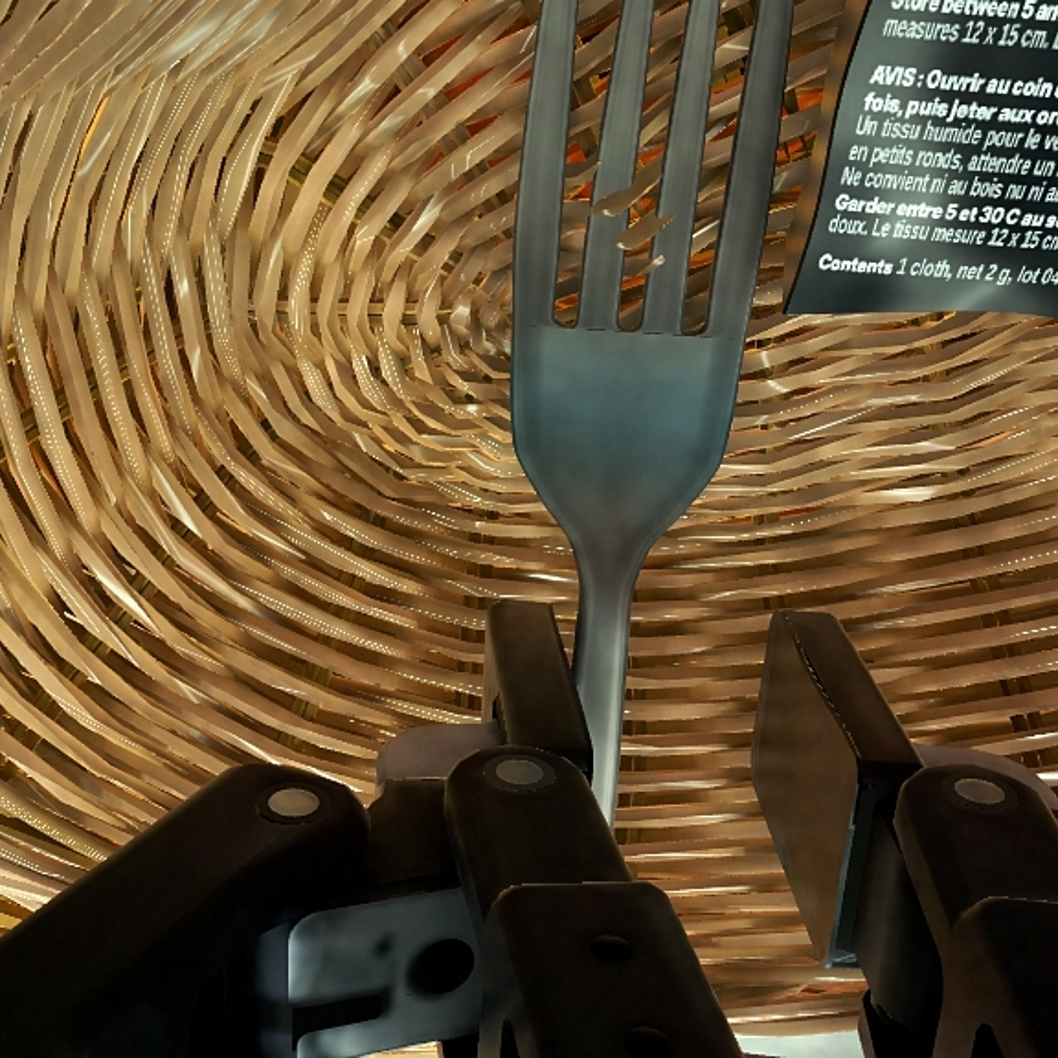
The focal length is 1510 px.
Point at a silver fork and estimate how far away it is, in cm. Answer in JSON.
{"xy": [651, 421], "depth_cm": 16.2}
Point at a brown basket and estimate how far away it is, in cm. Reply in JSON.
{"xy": [68, 67], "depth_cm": 12.4}
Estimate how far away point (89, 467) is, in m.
0.18
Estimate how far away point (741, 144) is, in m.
0.15
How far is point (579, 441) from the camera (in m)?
0.16
